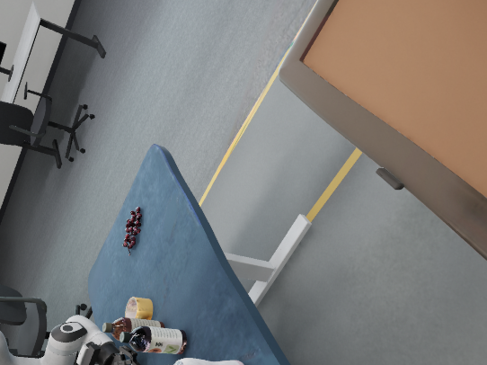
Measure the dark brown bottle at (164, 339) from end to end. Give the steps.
True size ≈ 15.8 cm
Endpoints: (130, 338), (186, 341)
Size in the image = √((186 − 130)² + (341 − 338)²) = 56 px
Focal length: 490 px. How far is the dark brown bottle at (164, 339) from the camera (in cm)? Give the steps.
Depth = focal length × true size ÷ size in the image = 490 × 15.8 ÷ 56 = 138.2 cm
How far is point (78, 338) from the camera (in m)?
1.53
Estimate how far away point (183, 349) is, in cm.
133.2
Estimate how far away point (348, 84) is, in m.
1.00
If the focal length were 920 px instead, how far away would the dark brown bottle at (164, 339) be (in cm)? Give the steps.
Depth = focal length × true size ÷ size in the image = 920 × 15.8 ÷ 56 = 259.6 cm
